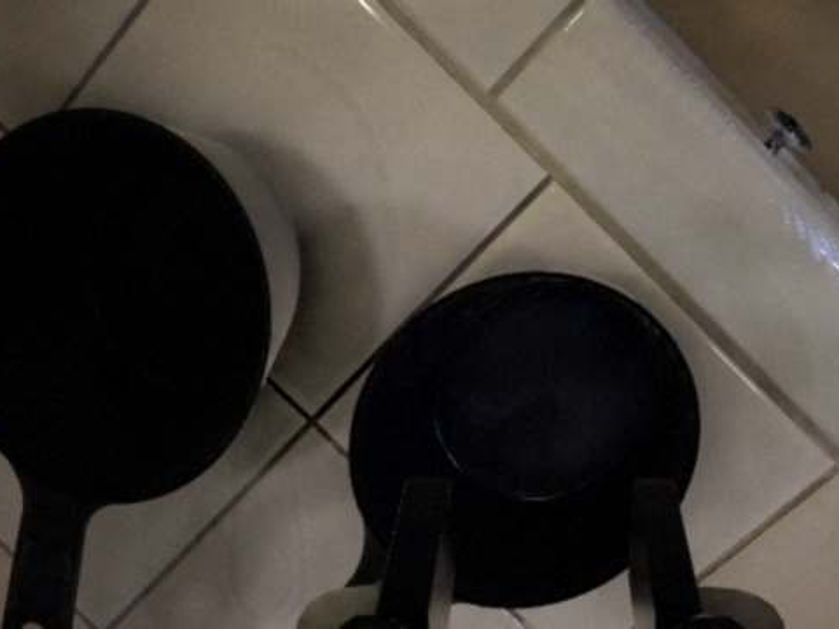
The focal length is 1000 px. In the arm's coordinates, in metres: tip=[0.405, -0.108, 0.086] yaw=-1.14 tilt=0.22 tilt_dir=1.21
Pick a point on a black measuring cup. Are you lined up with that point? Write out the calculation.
Black measuring cup: at (83, 331)
Going straight down, the gripper lands at: (596, 352)
Gap right in the picture ≈ -0.148 m
Gap up in the picture ≈ 0.001 m
Picture right, in the arm's axes = (cos(yaw), sin(yaw)) = (cos(-1.14), sin(-1.14)) = (0.418, -0.909)
Picture up, in the arm's axes = (-sin(yaw), cos(yaw)) = (0.909, 0.418)
Move = gap right × picture right + gap up × picture up = -0.148 × (0.418, -0.909) + 0.001 × (0.909, 0.418) = (-0.061, 0.135) m
Target = tip + move = (0.405, -0.108) + (-0.061, 0.135) = (0.344, 0.027) m
Distance to move = √((-0.061)² + 0.135²) = 0.148 m
Lined up (within 0.02 m)? 0.148 ≥ 0.02, so no
